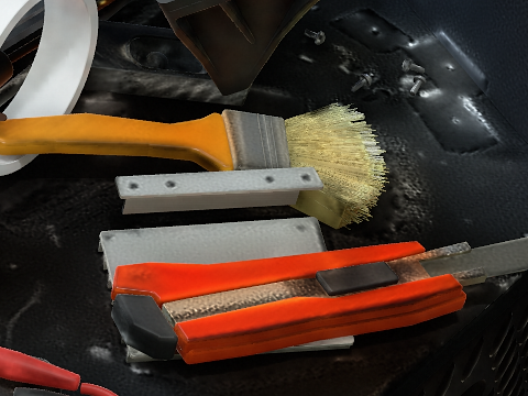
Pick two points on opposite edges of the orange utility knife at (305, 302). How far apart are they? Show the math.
True span ≈ 14.7 cm
Edge pixels: (112, 317), (461, 290)
Span in pixels = √((461 - 112)² + (317 - 290)²) = 350 px
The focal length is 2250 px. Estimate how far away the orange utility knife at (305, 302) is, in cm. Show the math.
Depth = focal length × true span / span in pixels = 2250 × 14.7 / 350 = 94.5 cm
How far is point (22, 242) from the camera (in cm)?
93.1
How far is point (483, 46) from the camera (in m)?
1.036
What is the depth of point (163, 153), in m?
0.952
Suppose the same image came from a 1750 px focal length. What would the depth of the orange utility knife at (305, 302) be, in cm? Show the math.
Depth = focal length × true span / span in pixels = 1750 × 14.7 / 350 = 73.5 cm
